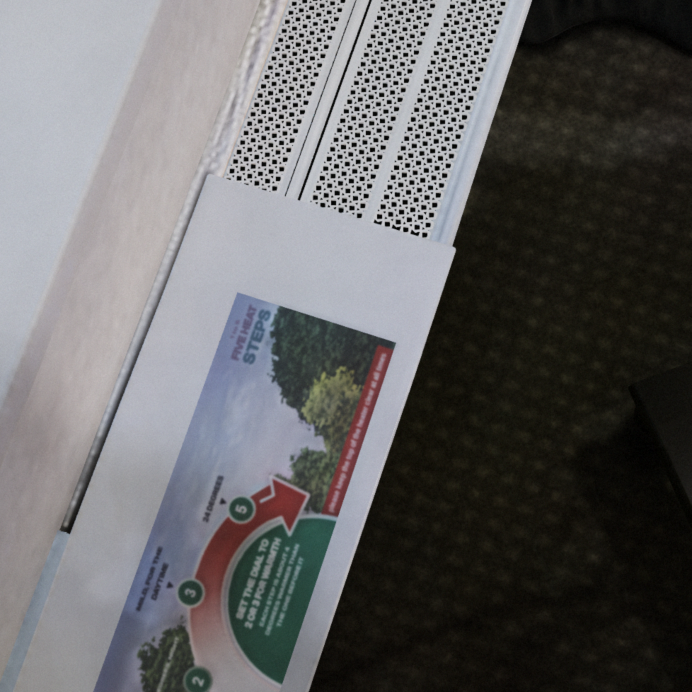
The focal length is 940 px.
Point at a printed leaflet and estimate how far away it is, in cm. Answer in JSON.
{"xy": [250, 431], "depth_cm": 42.2}
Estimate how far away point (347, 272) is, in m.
0.431
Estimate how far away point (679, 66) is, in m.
1.085
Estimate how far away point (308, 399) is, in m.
0.422
